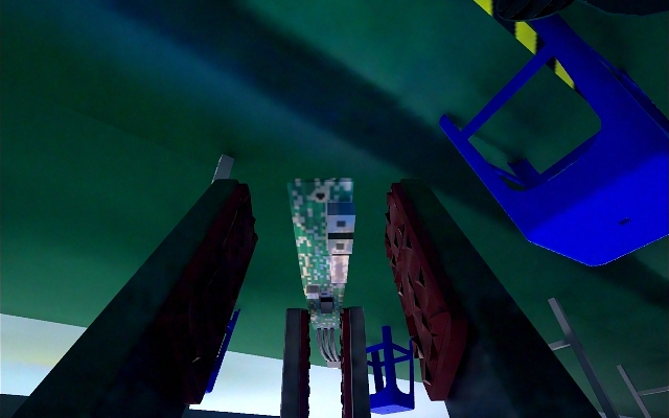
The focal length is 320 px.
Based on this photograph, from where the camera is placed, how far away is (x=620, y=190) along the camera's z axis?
1.798ft

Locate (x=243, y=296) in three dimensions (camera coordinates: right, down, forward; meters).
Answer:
(-0.514, 0.490, 1.778)

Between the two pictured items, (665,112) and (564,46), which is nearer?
(564,46)

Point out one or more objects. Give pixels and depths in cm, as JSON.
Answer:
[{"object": "stool", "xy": [619, 185], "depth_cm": 53.7}, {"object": "green circuit board", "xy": [331, 245], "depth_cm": 8.3}]

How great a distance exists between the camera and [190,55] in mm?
796

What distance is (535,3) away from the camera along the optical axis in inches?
23.44

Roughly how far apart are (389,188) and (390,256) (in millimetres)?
1115

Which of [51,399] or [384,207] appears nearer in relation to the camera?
[51,399]

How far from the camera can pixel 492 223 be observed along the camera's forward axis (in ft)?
4.380

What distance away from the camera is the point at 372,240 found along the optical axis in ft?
4.626

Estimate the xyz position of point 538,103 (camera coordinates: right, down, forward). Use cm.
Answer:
(59.5, -30.6, 92.1)

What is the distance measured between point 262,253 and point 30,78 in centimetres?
95.7

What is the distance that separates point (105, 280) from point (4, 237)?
0.432 m

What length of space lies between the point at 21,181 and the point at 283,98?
0.988 metres

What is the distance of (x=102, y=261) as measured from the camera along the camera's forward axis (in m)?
1.483

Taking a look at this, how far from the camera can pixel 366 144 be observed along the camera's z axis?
3.330ft

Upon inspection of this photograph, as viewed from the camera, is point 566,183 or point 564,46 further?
point 564,46

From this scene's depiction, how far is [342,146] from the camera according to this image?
1.019m
